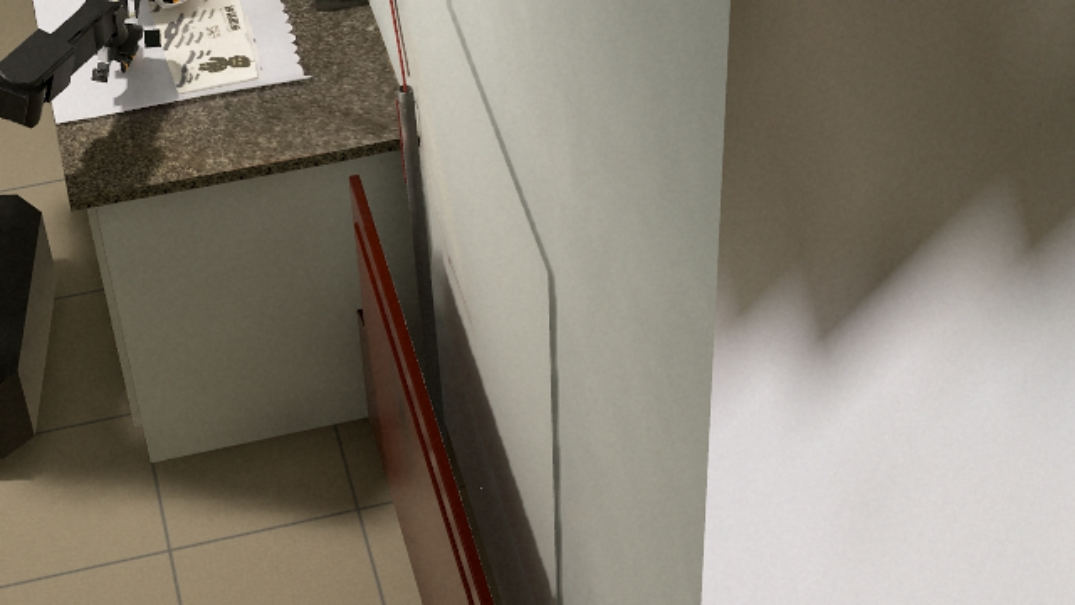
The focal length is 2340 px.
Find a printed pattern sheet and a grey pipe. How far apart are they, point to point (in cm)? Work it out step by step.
Printed pattern sheet: at (212, 57), depth ≈ 470.2 cm
Grey pipe: at (427, 313), depth ≈ 479.3 cm
Gap in the image plane ≈ 66.7 cm
Depth gap = 479.3 − 470.2 = 9.1 cm
Straight-line distance = √(gap in the image plane² + depth gap²) = √(66.7² + 9.1²) = 67.3 cm
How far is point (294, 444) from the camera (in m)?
5.071
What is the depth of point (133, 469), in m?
5.031
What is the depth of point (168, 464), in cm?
503.9
